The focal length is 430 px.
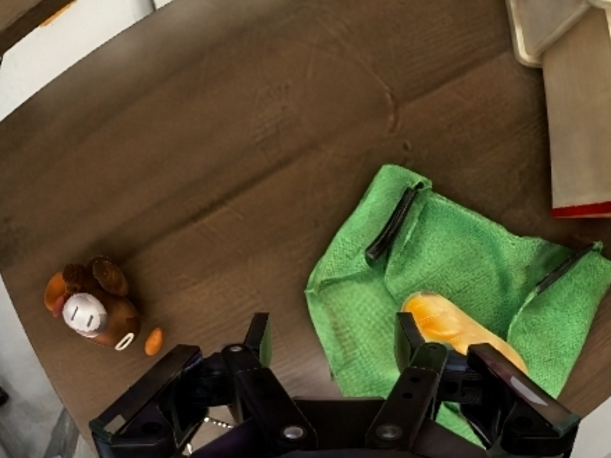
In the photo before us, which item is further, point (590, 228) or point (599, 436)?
point (599, 436)

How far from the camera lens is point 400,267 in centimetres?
27.0

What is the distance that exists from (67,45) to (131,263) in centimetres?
106.4

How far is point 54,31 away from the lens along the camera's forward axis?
1017 mm

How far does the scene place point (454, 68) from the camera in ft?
0.911

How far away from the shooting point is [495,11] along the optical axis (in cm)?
27.6

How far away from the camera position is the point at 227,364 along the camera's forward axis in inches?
5.76

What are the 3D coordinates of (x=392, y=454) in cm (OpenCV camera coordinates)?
(1.5, 4.1, 6.9)

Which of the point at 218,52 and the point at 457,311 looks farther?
the point at 218,52

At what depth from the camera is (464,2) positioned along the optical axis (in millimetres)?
278

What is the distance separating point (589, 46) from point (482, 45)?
9.0cm

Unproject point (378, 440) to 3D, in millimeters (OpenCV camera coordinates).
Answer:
(18, 54, 99)

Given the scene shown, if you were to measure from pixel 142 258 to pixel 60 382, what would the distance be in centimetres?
13.0

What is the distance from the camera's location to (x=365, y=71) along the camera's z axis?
0.281 metres

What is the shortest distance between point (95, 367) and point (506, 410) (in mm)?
281

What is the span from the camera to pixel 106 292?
25.3 centimetres

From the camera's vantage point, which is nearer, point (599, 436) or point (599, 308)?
point (599, 308)
